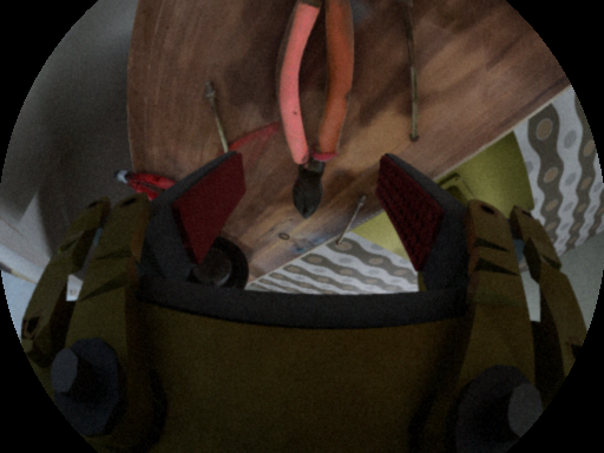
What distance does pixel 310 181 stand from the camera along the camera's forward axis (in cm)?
19.6

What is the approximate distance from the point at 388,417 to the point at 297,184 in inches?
7.90

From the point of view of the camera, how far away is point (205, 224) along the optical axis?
65mm

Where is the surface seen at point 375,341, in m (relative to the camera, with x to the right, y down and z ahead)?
(0.008, 0.012, 0.019)

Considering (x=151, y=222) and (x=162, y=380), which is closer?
(x=162, y=380)

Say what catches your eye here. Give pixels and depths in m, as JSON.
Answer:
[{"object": "long brass bolt", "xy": [413, 80], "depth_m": 0.104}]

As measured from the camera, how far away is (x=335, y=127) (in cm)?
14.2

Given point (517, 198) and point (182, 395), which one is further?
point (517, 198)

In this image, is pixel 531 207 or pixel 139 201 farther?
pixel 531 207

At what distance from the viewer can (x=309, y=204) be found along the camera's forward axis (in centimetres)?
22.6

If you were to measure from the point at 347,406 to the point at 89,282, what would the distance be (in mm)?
36

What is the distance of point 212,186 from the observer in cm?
6.8

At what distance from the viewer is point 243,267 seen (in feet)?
1.136

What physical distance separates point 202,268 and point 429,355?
0.327 m

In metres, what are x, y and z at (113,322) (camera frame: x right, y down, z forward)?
(-0.020, 0.010, 0.014)

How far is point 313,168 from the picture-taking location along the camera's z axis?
0.596ft

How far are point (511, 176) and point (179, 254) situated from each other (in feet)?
1.923

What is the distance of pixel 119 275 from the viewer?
2.0 cm
